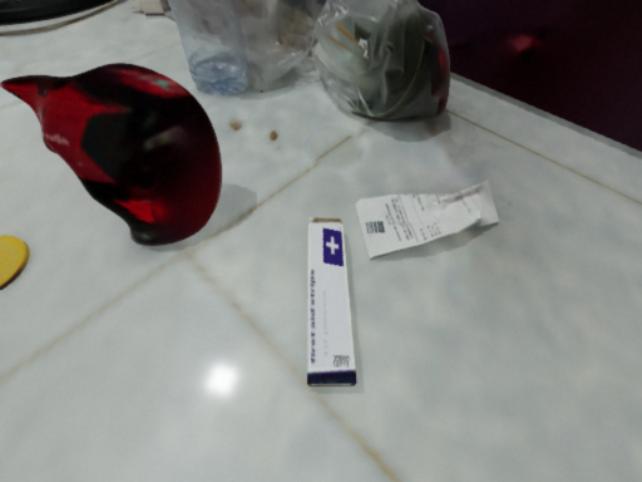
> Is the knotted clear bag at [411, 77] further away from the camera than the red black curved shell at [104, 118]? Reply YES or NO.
YES.
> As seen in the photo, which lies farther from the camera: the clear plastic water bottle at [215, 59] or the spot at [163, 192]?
The clear plastic water bottle at [215, 59].
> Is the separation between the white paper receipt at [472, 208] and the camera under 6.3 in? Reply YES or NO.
NO.
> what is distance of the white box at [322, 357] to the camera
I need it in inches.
8.4 in.
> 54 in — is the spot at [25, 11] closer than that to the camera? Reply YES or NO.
YES.
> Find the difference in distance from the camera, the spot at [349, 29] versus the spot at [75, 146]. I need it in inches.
5.6 in.
